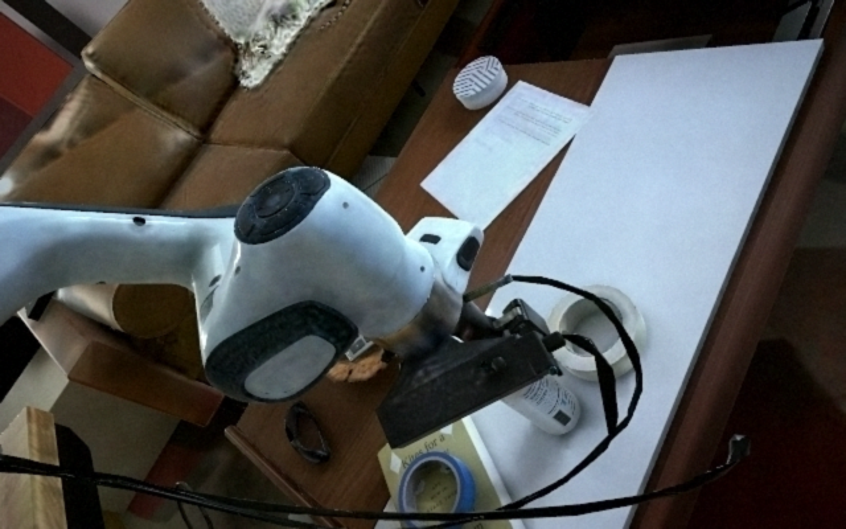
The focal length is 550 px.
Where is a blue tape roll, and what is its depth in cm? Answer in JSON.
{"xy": [456, 466], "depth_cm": 66.1}
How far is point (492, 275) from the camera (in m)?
0.86
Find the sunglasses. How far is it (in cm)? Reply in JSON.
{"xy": [292, 433], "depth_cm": 91.7}
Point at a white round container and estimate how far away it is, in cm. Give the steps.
Position in the image: (502, 83)
Edge pixels: (469, 108), (507, 77)
Size in pixels = √((507 - 469)² + (108 - 77)²) = 49 px
Actual size ≈ 9.3 cm
Distance from the camera = focal length · actual size / size in pixels = 550 · 9.3 / 49 = 104.4 cm
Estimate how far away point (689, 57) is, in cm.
84.3
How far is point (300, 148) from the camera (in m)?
1.52
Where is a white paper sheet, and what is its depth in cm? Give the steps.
Position in the image: (529, 121)
Edge pixels: (449, 210), (558, 95)
Size in pixels = √((558 - 449)² + (210 - 95)²) = 158 px
Actual size ≈ 28.1 cm
Distance from the camera = focal length · actual size / size in pixels = 550 · 28.1 / 158 = 97.8 cm
